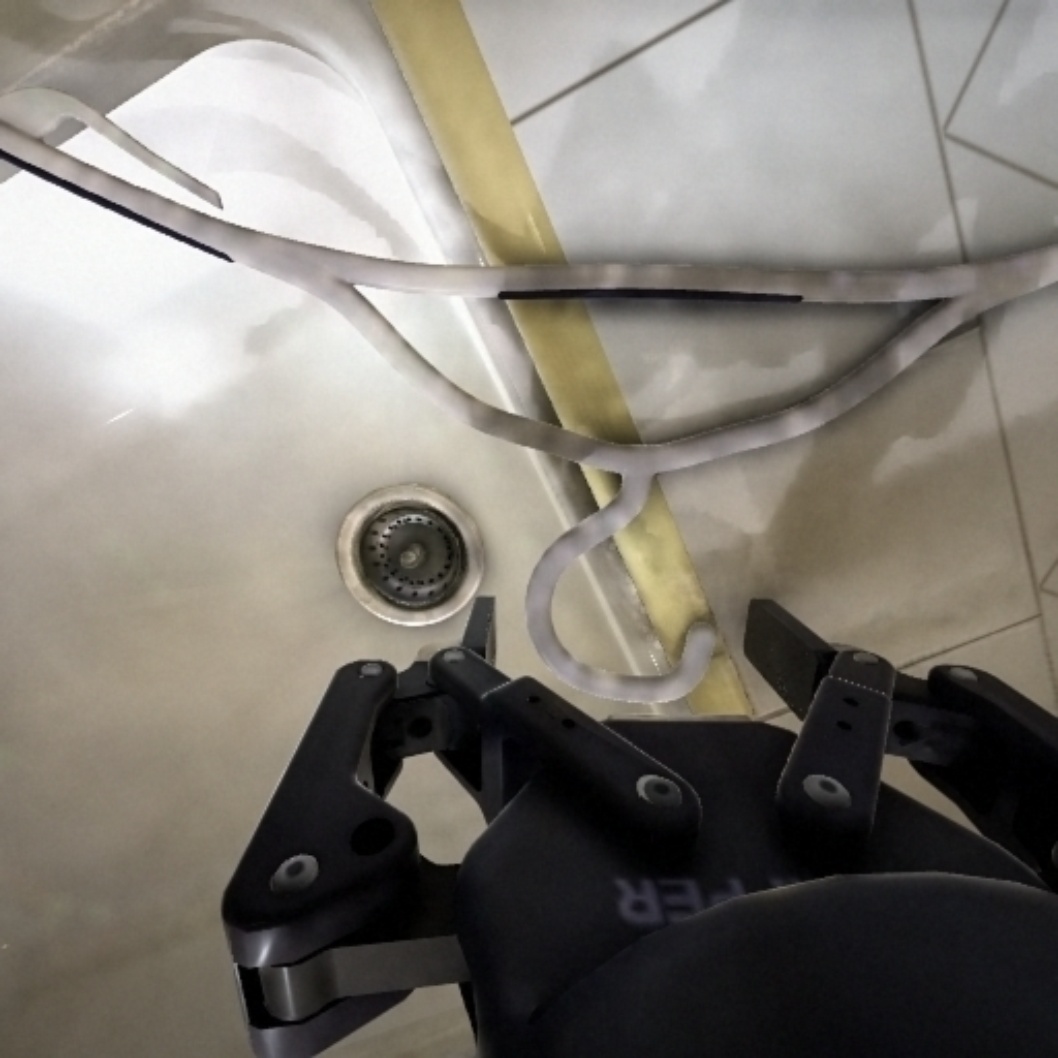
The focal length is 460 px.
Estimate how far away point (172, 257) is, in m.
0.23
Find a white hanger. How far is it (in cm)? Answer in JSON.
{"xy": [21, 118], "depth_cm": 12.6}
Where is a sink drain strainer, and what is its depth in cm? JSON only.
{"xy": [391, 554], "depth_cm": 37.5}
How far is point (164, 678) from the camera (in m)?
0.38
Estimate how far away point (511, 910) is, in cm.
5.9
